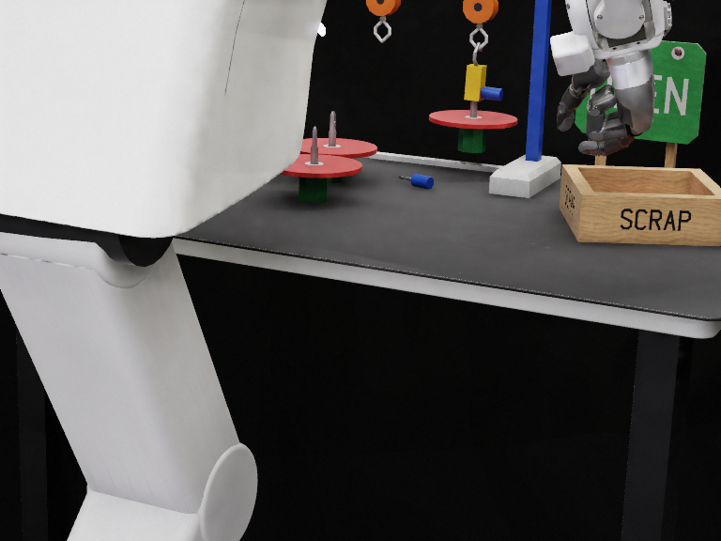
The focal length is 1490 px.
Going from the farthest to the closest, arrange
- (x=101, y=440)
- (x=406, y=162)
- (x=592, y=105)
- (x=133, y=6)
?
(x=406, y=162) → (x=592, y=105) → (x=101, y=440) → (x=133, y=6)

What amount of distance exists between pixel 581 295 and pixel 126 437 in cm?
50.1

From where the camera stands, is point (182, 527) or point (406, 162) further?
point (406, 162)

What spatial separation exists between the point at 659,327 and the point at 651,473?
386 millimetres

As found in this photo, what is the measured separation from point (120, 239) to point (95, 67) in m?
0.16

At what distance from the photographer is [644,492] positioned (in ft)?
6.05

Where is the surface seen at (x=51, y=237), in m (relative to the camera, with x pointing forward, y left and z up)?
(1.404, 0.292, 0.031)

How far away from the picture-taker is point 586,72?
1744 mm

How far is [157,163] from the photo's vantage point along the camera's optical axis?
1332 millimetres

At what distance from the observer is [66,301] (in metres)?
1.45

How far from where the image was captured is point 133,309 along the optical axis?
4.771 ft

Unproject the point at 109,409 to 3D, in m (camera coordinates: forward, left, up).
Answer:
(1.551, 0.262, -0.144)

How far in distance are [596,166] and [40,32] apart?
0.81 meters

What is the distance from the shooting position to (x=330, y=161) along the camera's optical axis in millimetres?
1932

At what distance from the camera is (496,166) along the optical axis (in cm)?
212.8

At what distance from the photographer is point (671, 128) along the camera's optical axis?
197.2 cm

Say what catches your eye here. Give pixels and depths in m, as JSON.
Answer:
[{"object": "crate", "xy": [599, 189], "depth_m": 1.902}, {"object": "yellow block", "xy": [479, 72], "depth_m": 2.061}, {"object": "orange cylinder", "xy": [384, 8], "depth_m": 2.093}]

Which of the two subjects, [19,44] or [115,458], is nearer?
[19,44]
